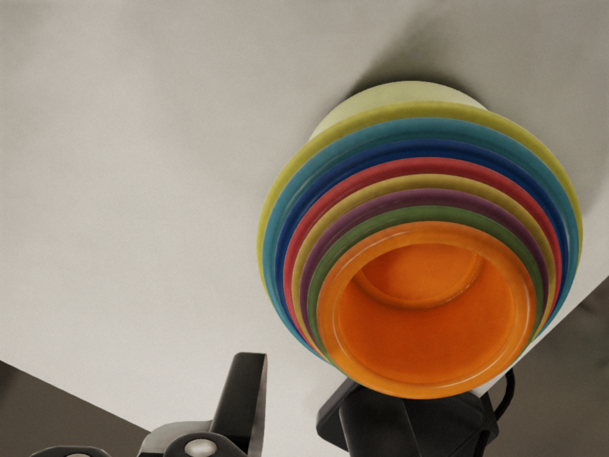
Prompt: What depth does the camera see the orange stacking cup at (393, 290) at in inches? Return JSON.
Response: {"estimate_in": 7.8}

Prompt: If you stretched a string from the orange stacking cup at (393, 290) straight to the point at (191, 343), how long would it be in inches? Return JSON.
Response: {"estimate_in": 4.0}

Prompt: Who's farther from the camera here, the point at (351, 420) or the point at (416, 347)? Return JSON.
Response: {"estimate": "point at (351, 420)"}

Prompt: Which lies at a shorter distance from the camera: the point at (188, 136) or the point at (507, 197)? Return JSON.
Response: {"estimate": "point at (507, 197)"}

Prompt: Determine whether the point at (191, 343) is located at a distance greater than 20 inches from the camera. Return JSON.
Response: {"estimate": false}

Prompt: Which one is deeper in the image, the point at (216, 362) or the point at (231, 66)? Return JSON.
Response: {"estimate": "point at (216, 362)"}

